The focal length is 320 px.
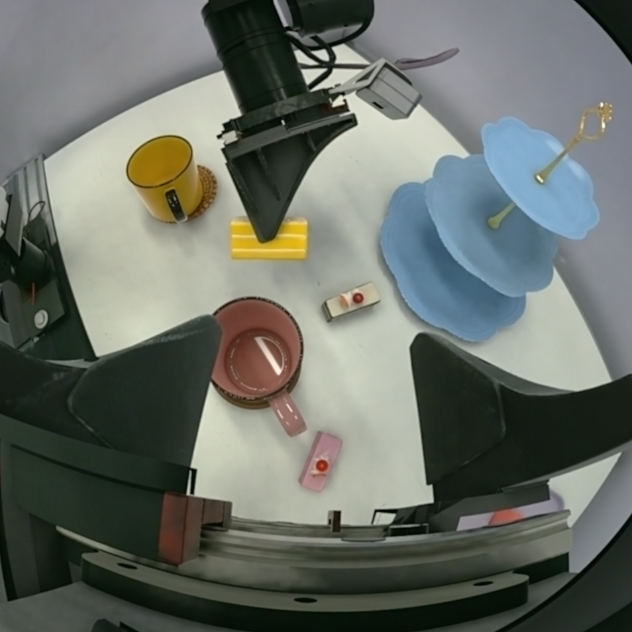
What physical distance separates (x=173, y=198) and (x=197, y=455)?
30.3 cm

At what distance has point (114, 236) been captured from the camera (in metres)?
0.398

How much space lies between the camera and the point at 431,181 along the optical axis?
1.128 feet

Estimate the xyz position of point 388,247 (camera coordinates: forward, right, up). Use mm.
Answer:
(420, 97, 92)

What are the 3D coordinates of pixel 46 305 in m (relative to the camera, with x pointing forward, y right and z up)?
(0.343, -0.378, 0.016)

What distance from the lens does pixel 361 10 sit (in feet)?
0.544

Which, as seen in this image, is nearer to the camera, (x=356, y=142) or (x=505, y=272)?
(x=505, y=272)

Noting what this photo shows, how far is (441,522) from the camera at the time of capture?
0.210 ft

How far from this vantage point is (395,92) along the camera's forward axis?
0.640ft

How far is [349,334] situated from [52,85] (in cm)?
66.0

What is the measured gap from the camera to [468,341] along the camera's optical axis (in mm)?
423

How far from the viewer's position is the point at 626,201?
0.310m

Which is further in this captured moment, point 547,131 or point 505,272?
point 547,131

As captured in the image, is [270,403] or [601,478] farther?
[601,478]

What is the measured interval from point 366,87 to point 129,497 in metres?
0.259

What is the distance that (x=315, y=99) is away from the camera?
0.620ft

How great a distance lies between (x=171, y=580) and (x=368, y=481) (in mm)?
389
